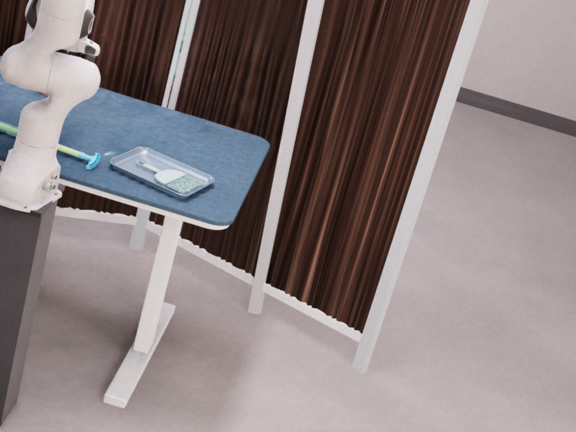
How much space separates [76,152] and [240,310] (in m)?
1.177

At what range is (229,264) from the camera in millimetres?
4765

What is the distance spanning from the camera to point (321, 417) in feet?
13.970

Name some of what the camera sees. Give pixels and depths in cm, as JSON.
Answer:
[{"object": "hand brush", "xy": [170, 179], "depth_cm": 381.5}]

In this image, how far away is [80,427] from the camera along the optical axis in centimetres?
387.5

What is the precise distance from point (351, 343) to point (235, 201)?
3.659ft

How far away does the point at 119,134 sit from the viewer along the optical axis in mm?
4049

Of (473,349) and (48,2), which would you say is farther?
(473,349)

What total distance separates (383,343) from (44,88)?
6.212 feet

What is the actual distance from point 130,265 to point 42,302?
0.478 meters

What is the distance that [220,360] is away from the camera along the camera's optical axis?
4.413 m

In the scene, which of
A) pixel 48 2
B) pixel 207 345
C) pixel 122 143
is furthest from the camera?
pixel 207 345

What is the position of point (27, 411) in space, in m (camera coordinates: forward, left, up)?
(3.881, 0.765, -0.575)

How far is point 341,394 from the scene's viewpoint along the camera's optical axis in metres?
4.416

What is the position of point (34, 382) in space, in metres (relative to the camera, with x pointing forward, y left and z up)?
(4.023, 0.775, -0.507)

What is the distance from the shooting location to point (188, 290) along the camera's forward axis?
4787mm

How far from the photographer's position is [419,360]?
476.2 cm

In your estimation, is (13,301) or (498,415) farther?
(498,415)
